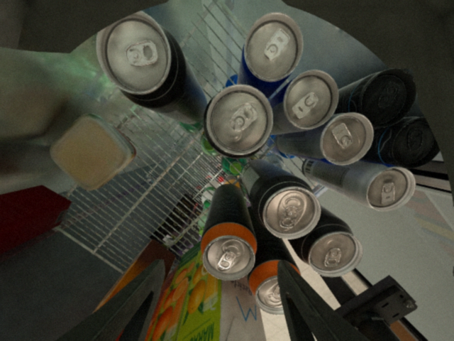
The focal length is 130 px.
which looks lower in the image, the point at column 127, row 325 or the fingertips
The point at column 127, row 325 is lower in the image.
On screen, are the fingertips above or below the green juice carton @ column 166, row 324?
The fingertips appear above the green juice carton @ column 166, row 324 in the picture.
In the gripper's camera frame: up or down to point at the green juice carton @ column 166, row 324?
Down in the wrist-cam view.
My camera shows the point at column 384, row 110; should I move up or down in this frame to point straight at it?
Go up.
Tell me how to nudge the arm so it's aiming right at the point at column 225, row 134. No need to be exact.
0 centimeters to the right and 8 centimeters up in the gripper's frame.
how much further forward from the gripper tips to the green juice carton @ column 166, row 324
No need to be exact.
5 centimeters along the approach axis.
